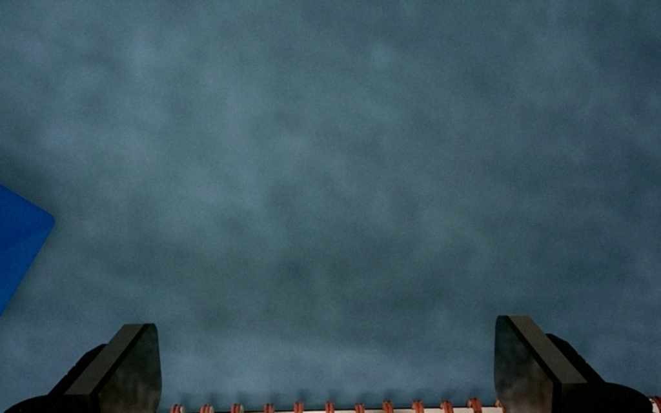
More than 5.4 cm between the camera and the surface at column 581, row 382? Format: JSON
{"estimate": true}
If I'm looking through this camera, how far away is the surface at column 120, row 402 in centimeters? Format: JSON
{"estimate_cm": 11.9}
Between the surface at column 537, row 391 and the surface at column 566, row 399, what's the distance in centimeters? Format: JSON
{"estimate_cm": 0.8}
What's the z-distance of the surface at column 570, row 379 from the camera in centimeters? Format: JSON
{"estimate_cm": 10.9}
how far away is the surface at column 122, row 385 from the camera in this shot
In centimeters, please. Format: JSON
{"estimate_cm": 12.0}
What depth does the camera see the surface at column 537, row 391 at in centimeters? Format: JSON
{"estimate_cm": 11.7}
What is the distance between the camera and the surface at column 566, row 399 in centimeters? Format: JSON
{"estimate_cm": 10.9}
